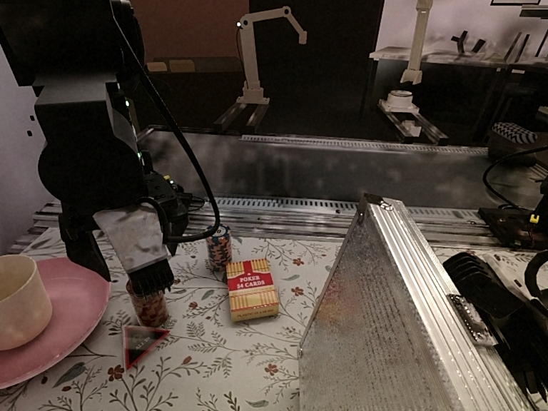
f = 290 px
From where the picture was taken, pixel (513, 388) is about 4 inches away.
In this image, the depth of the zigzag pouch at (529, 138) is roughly 38 inches.
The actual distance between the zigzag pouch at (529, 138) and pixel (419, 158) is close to 17 inches.
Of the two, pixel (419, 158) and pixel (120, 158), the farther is pixel (419, 158).
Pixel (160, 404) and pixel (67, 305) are 8 inches apart.
